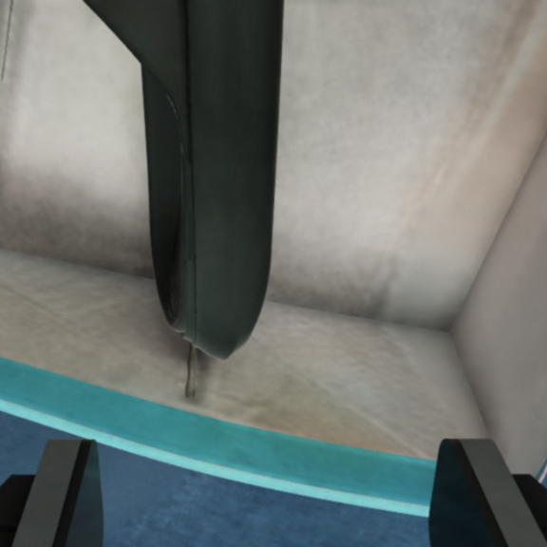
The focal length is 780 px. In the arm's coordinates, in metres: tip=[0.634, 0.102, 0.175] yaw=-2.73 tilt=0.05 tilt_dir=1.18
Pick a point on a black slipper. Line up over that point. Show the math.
Black slipper: pixel (229, 83)
Spot straight below the gripper: (263, 239)
Error right in the image ≈ -0.009 m
Error up in the image ≈ 0.043 m
Image right, in the arm's axes = (cos(yaw), sin(yaw)) = (cos(-2.73), sin(-2.73)) = (-0.916, -0.400)
Image up, in the arm's axes = (-sin(yaw), cos(yaw)) = (0.400, -0.916)
Move = error right × image right + error up × image up = -0.009 × (-0.916, -0.400) + 0.043 × (0.400, -0.916) = (0.025, -0.036) m
Goal = tip + move = (0.634, 0.102) + (0.025, -0.036) = (0.659, 0.066) m
Distance to move = √(0.025² + (-0.036)²) = 0.044 m
Lined up already (within 0.02 m)? 0.044 ≥ 0.02, so no
